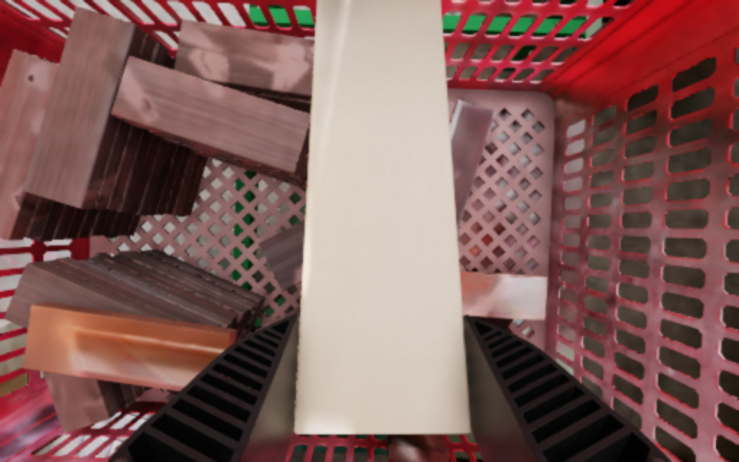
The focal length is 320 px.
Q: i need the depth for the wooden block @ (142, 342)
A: Approximately 23.0 cm.
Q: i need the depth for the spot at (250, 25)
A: Approximately 27.9 cm.
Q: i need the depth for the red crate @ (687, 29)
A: Approximately 22.8 cm.
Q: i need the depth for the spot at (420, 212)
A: Approximately 9.8 cm.
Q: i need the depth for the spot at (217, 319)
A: Approximately 28.2 cm.
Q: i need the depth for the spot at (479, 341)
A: Approximately 8.1 cm.
